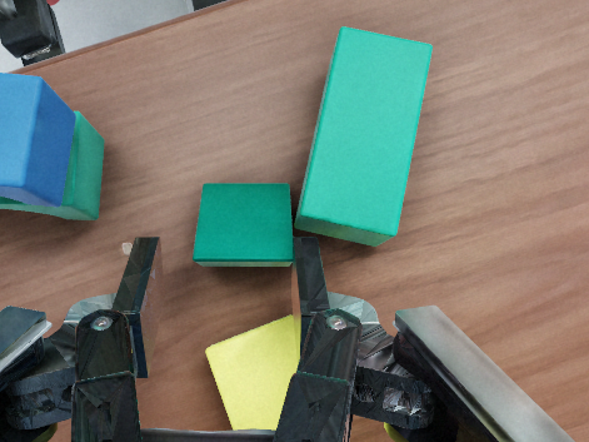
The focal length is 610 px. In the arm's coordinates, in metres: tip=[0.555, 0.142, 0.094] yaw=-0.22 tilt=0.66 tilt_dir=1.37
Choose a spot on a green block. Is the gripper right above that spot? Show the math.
Green block: at (259, 209)
Where the gripper would land: (229, 265)
Error right in the picture ~ 0.010 m
Error up in the picture ~ 0.016 m
Picture right, in the arm's axes = (cos(yaw), sin(yaw)) = (cos(-0.22), sin(-0.22)) = (0.976, -0.218)
Picture up, in the arm's axes = (-sin(yaw), cos(yaw)) = (0.218, 0.976)
Move = error right * picture right + error up * picture up = 0.010 * (0.976, -0.218) + 0.016 * (0.218, 0.976) = (0.013, 0.013) m
Target = tip + move = (0.555, 0.142) + (0.013, 0.013) = (0.568, 0.155) m
Length of the move = sqrt(0.013**2 + 0.013**2) = 0.018 m
Lined up (within 0.02 m)? 0.018 < 0.02, so yes
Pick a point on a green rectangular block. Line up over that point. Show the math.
Green rectangular block: at (373, 155)
Where the gripper would land: (229, 265)
Error right in the picture ~ 0.044 m
Error up in the picture ~ 0.029 m
Picture right, in the arm's axes = (cos(yaw), sin(yaw)) = (cos(-0.22), sin(-0.22)) = (0.976, -0.218)
Picture up, in the arm's axes = (-sin(yaw), cos(yaw)) = (0.218, 0.976)
Move = error right * picture right + error up * picture up = 0.044 * (0.976, -0.218) + 0.029 * (0.218, 0.976) = (0.049, 0.019) m
Target = tip + move = (0.555, 0.142) + (0.049, 0.019) = (0.604, 0.161) m
Length of the move = sqrt(0.049**2 + 0.019**2) = 0.053 m
Lined up before the move (within 0.02 m)? 0.053 >= 0.02, so no
